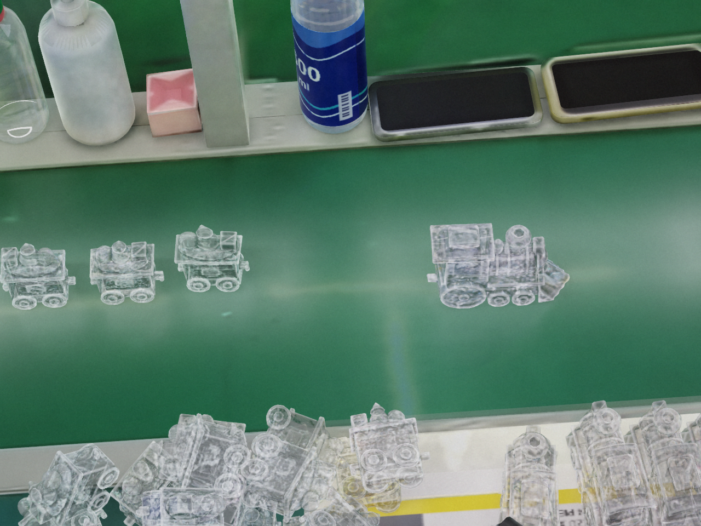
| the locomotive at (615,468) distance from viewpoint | 1.21 m |
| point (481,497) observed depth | 1.29 m |
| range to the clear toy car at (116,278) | 1.38 m |
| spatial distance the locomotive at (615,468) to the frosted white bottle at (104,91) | 0.58 m |
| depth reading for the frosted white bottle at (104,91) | 1.45 m |
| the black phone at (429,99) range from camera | 1.52 m |
